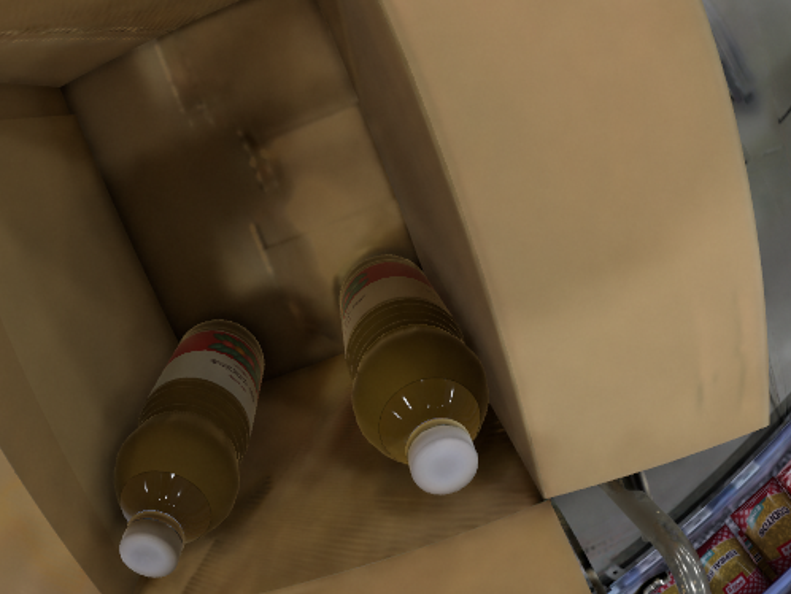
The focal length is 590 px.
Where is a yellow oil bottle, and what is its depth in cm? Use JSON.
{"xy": [191, 437], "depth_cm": 32.1}
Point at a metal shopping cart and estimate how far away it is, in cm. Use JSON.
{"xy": [677, 555], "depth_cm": 29.1}
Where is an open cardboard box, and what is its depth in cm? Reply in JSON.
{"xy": [19, 221], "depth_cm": 33.8}
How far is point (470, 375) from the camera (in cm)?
29.3
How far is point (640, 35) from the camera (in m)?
0.18
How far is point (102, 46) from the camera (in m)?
0.41
